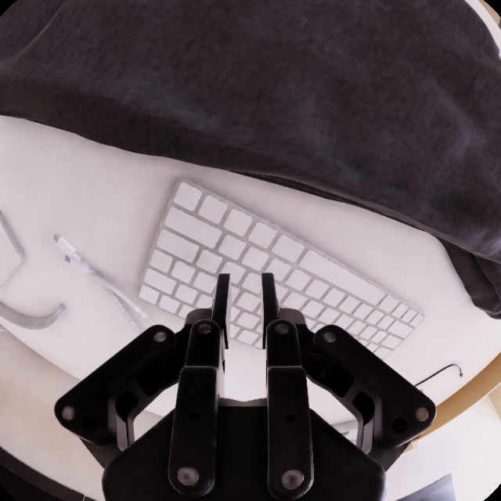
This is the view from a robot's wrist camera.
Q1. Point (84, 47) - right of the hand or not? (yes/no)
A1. No.

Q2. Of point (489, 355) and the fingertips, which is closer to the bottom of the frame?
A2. Point (489, 355).

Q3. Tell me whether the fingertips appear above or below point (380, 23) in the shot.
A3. Below.

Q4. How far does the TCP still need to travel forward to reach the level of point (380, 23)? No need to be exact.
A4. Approximately 1 cm.

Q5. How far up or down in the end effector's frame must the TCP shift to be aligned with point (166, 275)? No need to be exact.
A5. Down: 2 cm.

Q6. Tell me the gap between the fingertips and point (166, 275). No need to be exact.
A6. Approximately 8 cm.

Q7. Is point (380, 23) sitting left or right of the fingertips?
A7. Right.

